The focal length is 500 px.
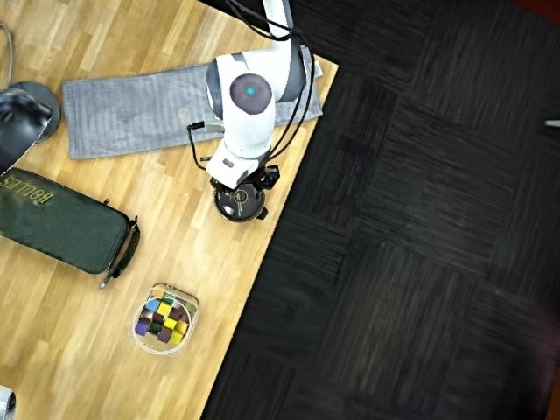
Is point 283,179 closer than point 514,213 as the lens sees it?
Yes

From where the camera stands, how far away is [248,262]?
4.155 feet

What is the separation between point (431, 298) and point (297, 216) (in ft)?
2.235

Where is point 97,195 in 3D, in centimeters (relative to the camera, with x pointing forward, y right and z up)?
(121.3, -44.3, 3.5)

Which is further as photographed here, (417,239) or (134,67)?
(417,239)

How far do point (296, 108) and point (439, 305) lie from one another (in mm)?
1504

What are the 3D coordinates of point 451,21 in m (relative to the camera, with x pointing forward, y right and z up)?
(2.186, 0.753, 0.826)

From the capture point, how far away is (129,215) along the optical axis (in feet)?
4.013

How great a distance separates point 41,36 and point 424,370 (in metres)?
1.855

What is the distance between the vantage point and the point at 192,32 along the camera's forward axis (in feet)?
4.143

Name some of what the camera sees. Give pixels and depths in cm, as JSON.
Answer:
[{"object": "dark green case", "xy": [92, 226], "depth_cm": 113.8}]

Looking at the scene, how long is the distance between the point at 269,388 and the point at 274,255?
53.6 cm

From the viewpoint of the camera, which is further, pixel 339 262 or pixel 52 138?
pixel 339 262

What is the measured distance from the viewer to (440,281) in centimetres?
213.7

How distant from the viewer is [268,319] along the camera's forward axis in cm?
201.2

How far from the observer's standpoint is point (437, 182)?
2.150m

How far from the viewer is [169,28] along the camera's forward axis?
4.113 ft

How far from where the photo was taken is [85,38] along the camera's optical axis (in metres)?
1.220
